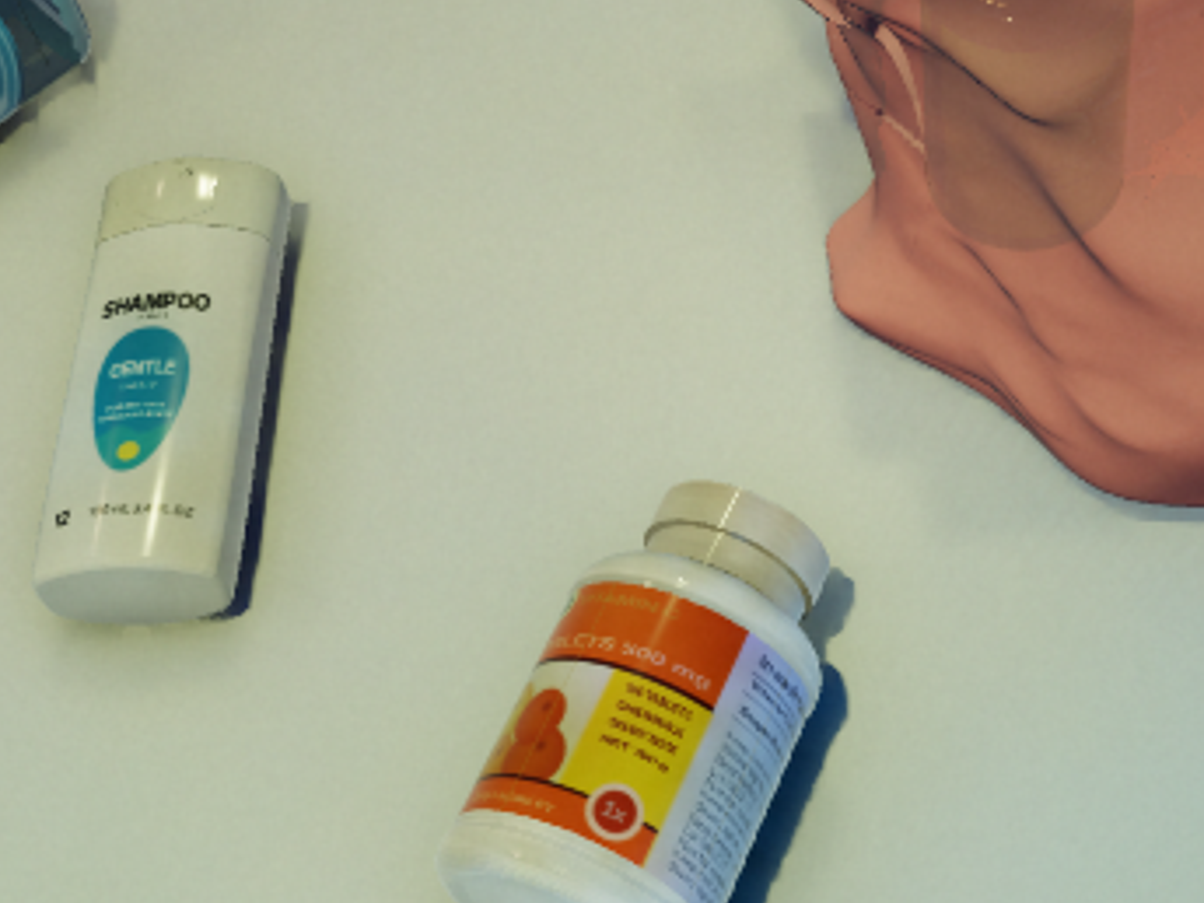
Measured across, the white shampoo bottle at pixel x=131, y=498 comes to 4.6cm.
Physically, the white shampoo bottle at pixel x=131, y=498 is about 10.1cm in length.
